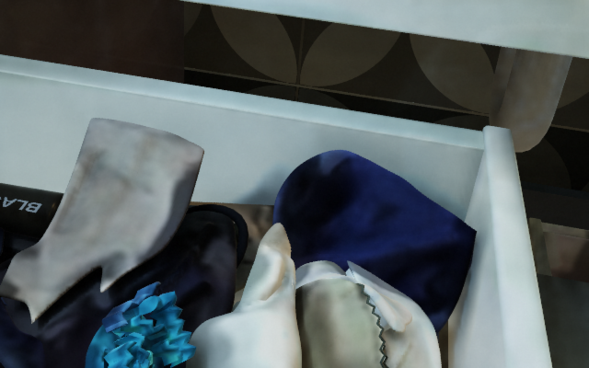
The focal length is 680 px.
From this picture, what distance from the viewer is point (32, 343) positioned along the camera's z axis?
19.4 cm

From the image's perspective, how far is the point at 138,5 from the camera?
0.633 metres

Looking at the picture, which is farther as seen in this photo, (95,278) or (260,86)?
(260,86)

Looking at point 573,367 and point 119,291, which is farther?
point 573,367

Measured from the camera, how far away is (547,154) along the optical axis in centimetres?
76.9

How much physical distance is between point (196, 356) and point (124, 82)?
0.153 metres

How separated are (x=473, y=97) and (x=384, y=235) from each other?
535 millimetres

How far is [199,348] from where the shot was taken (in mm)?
181

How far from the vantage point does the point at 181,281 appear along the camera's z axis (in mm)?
211

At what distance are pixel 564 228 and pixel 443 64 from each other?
218 millimetres

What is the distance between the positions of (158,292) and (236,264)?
3.8cm

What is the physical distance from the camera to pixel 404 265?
9.91 inches

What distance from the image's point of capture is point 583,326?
0.346m

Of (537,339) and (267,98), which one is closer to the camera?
(537,339)

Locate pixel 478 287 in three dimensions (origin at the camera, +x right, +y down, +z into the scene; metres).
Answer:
(0.062, 0.035, 0.230)

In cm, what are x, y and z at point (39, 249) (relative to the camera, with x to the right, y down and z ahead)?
(-7.9, 2.0, 20.8)

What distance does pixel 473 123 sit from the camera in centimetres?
76.8
